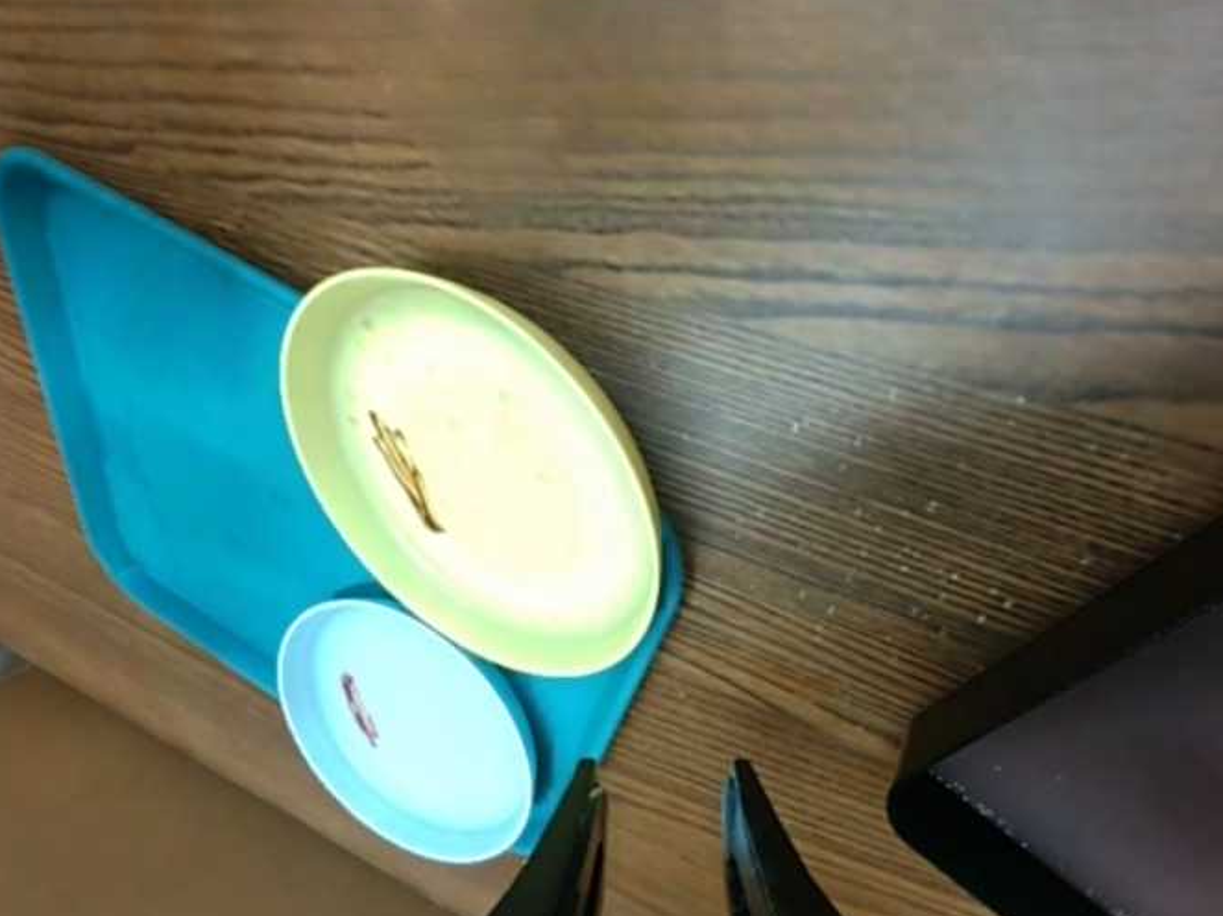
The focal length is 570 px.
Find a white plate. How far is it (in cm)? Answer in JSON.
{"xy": [420, 726], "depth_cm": 36.4}
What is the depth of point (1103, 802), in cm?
21.4
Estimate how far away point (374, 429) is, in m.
0.262
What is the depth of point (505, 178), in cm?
20.7
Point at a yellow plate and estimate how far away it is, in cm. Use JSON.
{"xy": [568, 567], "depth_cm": 25.8}
